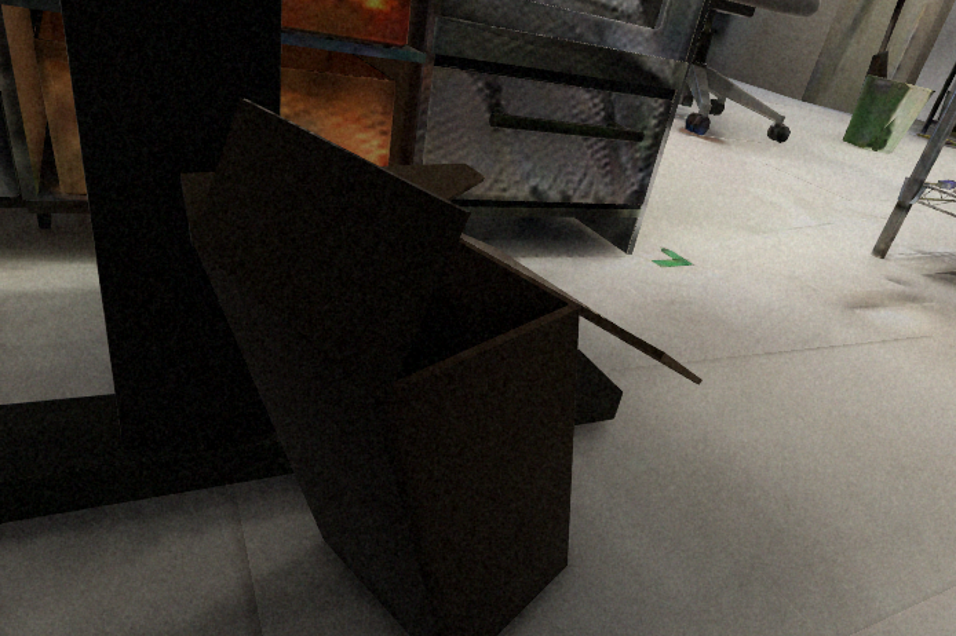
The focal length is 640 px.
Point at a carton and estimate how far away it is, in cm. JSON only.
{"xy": [470, 485], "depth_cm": 24.4}
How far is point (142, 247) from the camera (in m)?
0.29
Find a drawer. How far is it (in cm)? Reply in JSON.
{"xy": [619, 149], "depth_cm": 80.5}
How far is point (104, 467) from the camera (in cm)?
33.2
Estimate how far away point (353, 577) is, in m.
0.36
